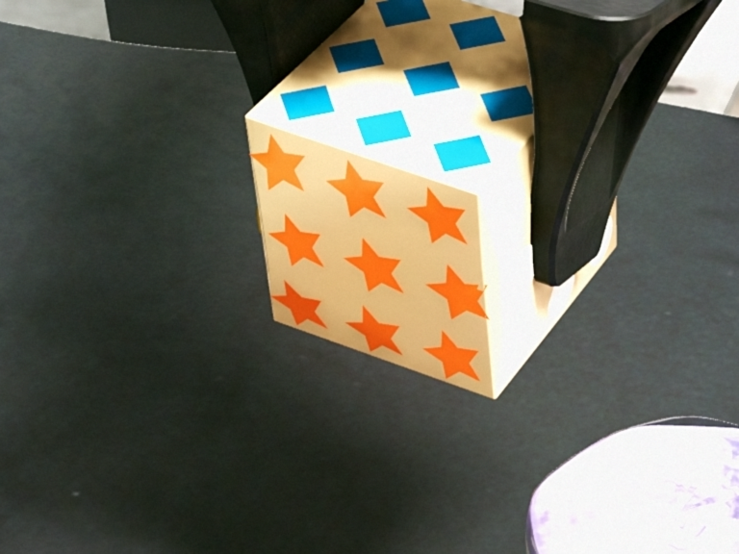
Which sits in front relative to the camera, the spot at pixel <607, 31> or the spot at pixel <15, 502>? Answer: The spot at pixel <607, 31>
which is deeper the spot at pixel <216, 135> or the spot at pixel <583, 227> Answer: The spot at pixel <216, 135>
Quick one: depth of the spot at pixel <633, 496>? A rough figure will do. Answer: 20 inches
Report the depth value at the spot at pixel <182, 302>. A rough figure will do. Answer: 29 inches
Give the depth of the spot at pixel <151, 388> relative to the camera. A rough figure will do. Answer: 28 inches
